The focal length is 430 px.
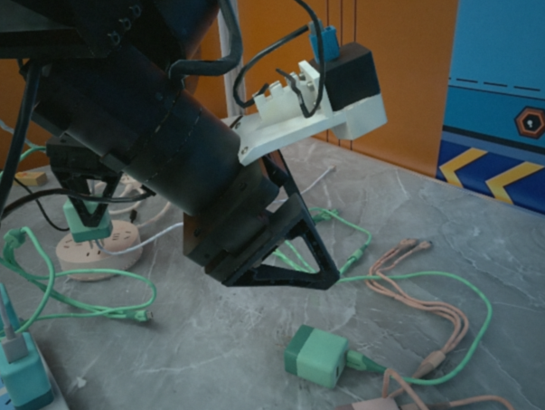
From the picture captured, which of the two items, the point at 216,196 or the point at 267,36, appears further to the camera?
the point at 267,36

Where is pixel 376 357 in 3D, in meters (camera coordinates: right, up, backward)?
(0.093, -0.136, -0.384)

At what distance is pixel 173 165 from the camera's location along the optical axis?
9.00 inches

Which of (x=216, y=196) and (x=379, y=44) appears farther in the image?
(x=379, y=44)

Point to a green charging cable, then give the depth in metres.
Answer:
(483, 297), 0.407 metres

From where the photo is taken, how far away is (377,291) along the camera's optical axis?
1.496ft

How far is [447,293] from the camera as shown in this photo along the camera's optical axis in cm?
45.3

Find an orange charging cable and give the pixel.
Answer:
(422, 368)

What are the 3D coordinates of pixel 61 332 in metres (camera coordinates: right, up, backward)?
(-0.217, -0.131, -0.436)

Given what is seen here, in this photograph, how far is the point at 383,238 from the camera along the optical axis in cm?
55.6

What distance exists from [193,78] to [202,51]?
0.732 m

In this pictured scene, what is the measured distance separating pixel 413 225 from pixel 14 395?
1.570 ft

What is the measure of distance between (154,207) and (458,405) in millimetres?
504

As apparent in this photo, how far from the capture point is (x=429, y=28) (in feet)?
2.217

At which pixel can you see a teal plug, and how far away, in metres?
(32, 394), 0.310 metres

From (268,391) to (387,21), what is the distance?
634mm

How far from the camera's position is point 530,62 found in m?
0.577

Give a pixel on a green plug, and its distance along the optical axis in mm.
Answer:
[311, 361], 351 mm

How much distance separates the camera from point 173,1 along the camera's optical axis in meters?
0.237

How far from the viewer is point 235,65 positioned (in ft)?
0.792

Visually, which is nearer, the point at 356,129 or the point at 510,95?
the point at 356,129
